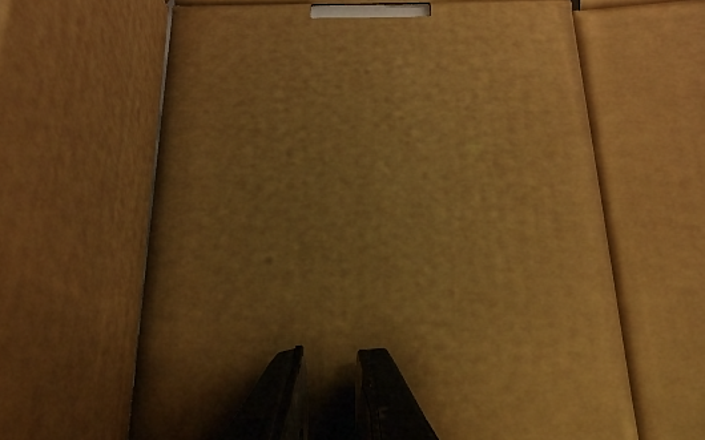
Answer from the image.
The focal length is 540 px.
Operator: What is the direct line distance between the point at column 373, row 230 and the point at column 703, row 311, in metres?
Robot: Approx. 0.070m
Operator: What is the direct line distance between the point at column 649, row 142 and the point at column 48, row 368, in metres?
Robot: Approx. 0.126m
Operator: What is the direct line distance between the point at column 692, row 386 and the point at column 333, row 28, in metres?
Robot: Approx. 0.111m
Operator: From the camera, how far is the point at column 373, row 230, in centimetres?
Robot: Approx. 11.8cm
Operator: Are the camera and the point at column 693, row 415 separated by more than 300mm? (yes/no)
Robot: No
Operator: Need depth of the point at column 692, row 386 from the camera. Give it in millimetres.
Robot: Approx. 110mm
